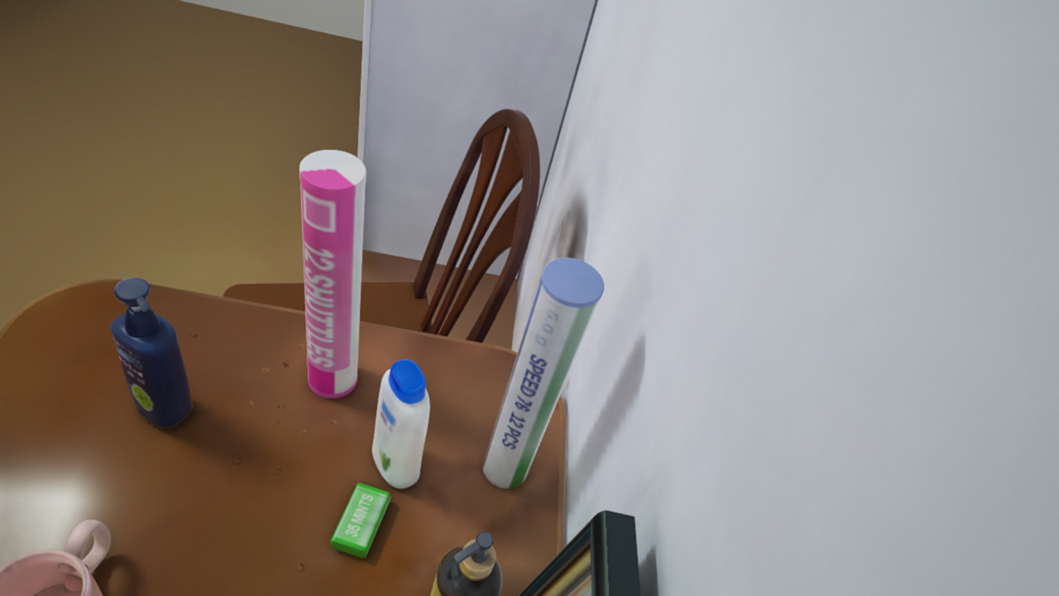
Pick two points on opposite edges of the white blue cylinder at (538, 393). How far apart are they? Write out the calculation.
Actual size ~ 6.4 cm
Opposite edges: (508, 382), (558, 400)
Size in the image = sqrt((558 - 508)**2 + (400 - 382)**2) = 53 px
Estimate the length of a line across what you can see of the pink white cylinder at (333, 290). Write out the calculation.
Actual size ~ 6.9 cm
Opposite edges: (304, 290), (360, 290)
Size in the image = 360 - 304 = 56 px
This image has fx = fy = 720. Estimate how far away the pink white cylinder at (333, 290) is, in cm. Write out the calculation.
Depth = focal length * actual size / size in the image = 720 * 6.9 / 56 = 88.7 cm
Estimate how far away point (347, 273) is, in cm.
87.7
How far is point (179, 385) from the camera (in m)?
0.921
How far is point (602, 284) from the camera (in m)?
0.751
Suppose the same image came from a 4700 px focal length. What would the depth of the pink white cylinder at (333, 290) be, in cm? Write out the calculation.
Depth = focal length * actual size / size in the image = 4700 * 6.9 / 56 = 579.1 cm
